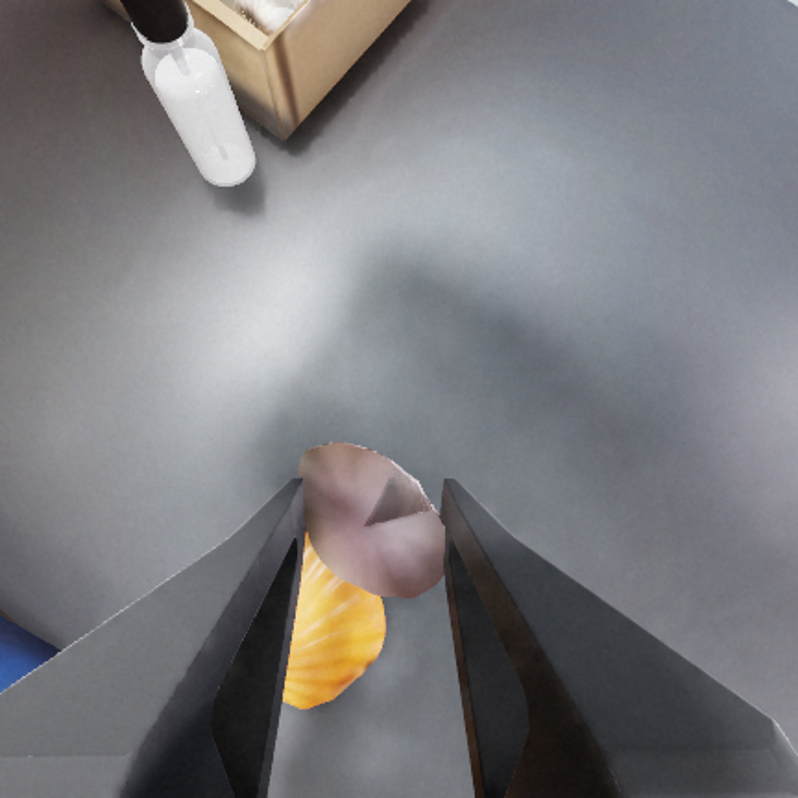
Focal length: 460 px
To bring the tool in line with the bottle, nudge it left.
The distance between the lens and the bottle is 14 centimetres.
